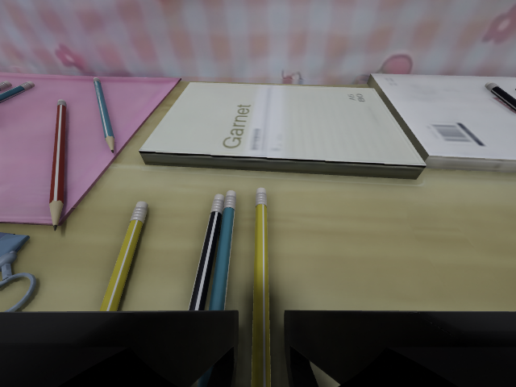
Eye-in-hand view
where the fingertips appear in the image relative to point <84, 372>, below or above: above
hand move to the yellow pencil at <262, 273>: 0.001 metres to the right, 0.016 metres up and 0.020 metres forward
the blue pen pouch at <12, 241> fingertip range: 0.144 metres
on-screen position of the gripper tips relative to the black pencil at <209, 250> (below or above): below
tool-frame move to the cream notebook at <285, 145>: 0.019 metres to the right, 0.098 metres up and 0.072 metres forward
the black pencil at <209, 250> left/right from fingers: 0.027 metres to the left
